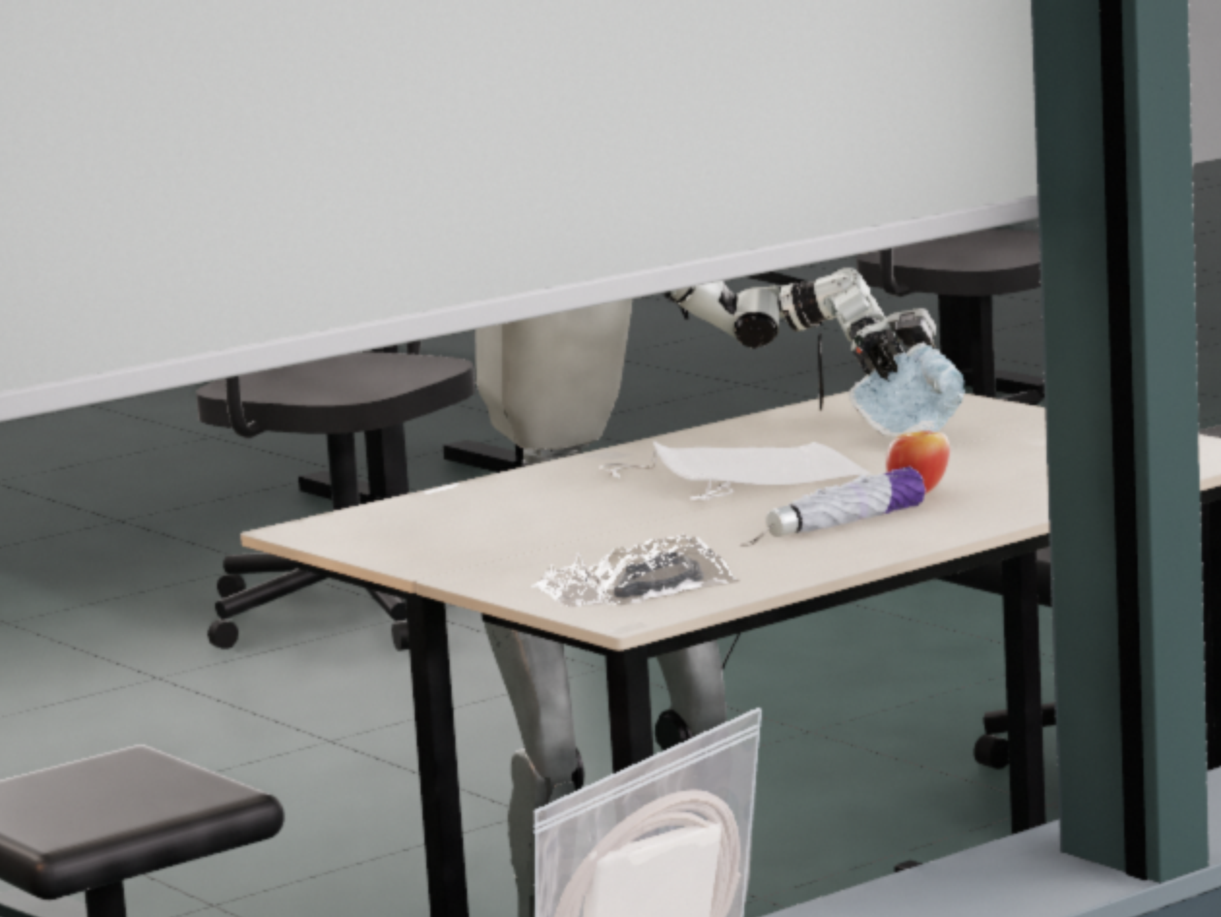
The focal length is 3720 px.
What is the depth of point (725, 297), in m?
5.31
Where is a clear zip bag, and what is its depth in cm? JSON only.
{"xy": [665, 830], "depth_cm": 392.2}
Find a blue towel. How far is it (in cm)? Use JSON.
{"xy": [894, 411], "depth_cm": 510.8}
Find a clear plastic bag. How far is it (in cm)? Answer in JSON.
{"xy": [685, 569], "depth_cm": 443.4}
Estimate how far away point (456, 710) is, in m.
6.69
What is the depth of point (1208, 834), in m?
4.35
